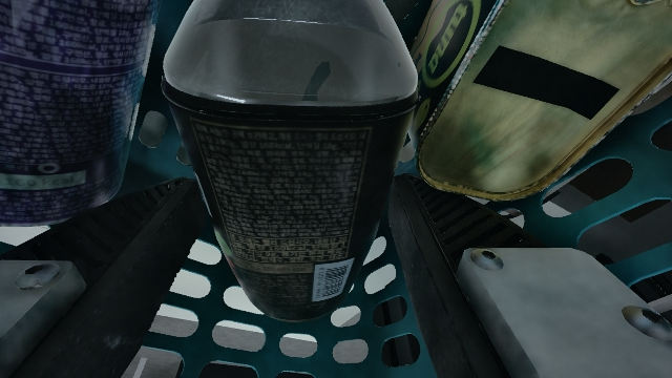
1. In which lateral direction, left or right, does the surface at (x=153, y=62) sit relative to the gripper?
Left!
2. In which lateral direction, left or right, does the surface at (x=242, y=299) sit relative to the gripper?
Left!
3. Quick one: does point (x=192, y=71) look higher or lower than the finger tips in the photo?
Higher
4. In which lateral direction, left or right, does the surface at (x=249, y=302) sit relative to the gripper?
Left!
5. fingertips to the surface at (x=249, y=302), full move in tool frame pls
6.4 cm to the left; 16.4 cm down; 7.4 cm forward
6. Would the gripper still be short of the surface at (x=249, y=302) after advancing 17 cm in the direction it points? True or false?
false
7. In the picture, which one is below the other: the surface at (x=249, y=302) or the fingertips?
The surface at (x=249, y=302)
